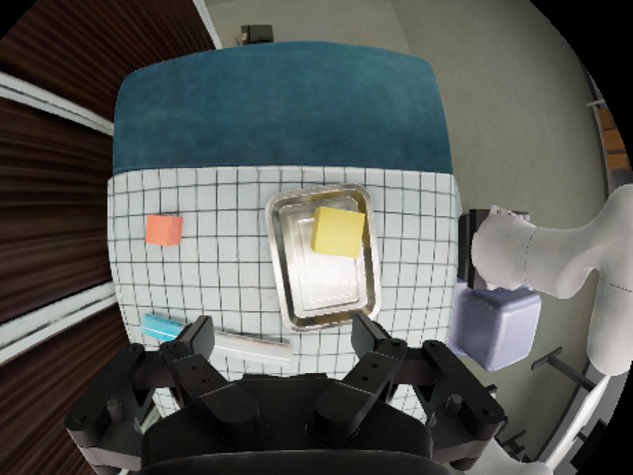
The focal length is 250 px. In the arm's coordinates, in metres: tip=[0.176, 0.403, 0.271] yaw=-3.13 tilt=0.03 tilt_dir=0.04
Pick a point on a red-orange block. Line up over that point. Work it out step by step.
Red-orange block: pixel (160, 226)
Going straight down, the gripper lands at: (285, 257)
Offset right in the image ≈ -0.212 m
Offset up in the image ≈ 0.061 m
Image right, in the arm's axes = (cos(yaw), sin(yaw)) = (cos(-3.13), sin(-3.13)) = (-1.000, -0.012)
Image up, in the arm's axes = (-sin(yaw), cos(yaw)) = (0.012, -1.000)
Move = offset right × image right + offset up × image up = -0.212 × (-1.000, -0.012) + 0.061 × (0.012, -1.000) = (0.213, -0.058) m
Target = tip + move = (0.176, 0.403) + (0.213, -0.058) = (0.389, 0.345) m
Distance to move = √(0.213² + (-0.058)²) = 0.221 m
Lined up before moving (within 0.02 m)? 0.221 ≥ 0.02, so no
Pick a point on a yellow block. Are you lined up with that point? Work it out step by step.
Yellow block: pixel (343, 237)
Going straight down, the gripper lands at: (285, 257)
Offset right in the image ≈ 0.085 m
Offset up in the image ≈ 0.039 m
Image right, in the arm's axes = (cos(yaw), sin(yaw)) = (cos(-3.13), sin(-3.13)) = (-1.000, -0.012)
Image up, in the arm's axes = (-sin(yaw), cos(yaw)) = (0.012, -1.000)
Move = offset right × image right + offset up × image up = 0.085 × (-1.000, -0.012) + 0.039 × (0.012, -1.000) = (-0.085, -0.040) m
Target = tip + move = (0.176, 0.403) + (-0.085, -0.040) = (0.091, 0.363) m
Distance to move = √((-0.085)² + (-0.040)²) = 0.094 m
Lined up (within 0.02 m)? 0.094 ≥ 0.02, so no
